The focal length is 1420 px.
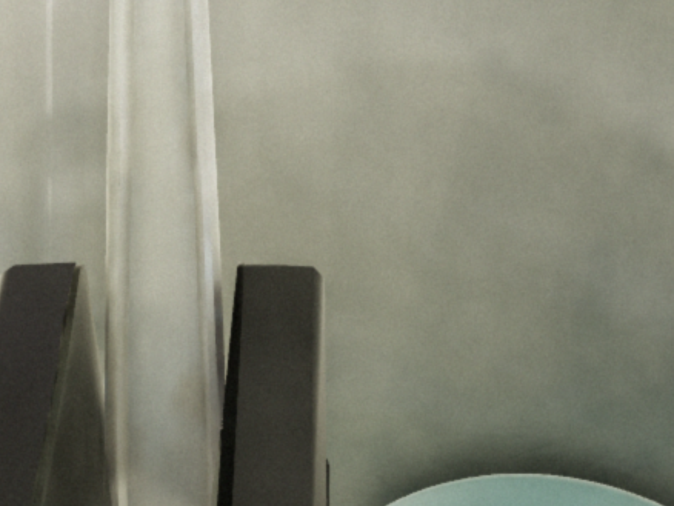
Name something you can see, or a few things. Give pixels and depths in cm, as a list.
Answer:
- white plastic utensil (171, 372): 11.7 cm

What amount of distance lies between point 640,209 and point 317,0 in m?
0.047

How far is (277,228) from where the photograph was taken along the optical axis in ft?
0.620

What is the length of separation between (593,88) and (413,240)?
0.103 feet

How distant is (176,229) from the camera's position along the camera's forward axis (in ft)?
0.371

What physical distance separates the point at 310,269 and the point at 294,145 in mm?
69

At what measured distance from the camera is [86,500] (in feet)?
0.359

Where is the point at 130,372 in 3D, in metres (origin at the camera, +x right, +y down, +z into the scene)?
(-0.017, 0.010, 0.116)

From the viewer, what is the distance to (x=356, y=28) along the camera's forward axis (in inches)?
6.79

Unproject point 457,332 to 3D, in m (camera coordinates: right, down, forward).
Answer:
(0.016, 0.011, 0.190)

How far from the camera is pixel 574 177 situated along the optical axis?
6.89 inches

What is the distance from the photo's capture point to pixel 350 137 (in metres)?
0.180

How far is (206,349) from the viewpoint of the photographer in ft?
0.376

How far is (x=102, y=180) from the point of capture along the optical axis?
0.617 feet

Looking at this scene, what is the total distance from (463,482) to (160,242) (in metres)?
0.090
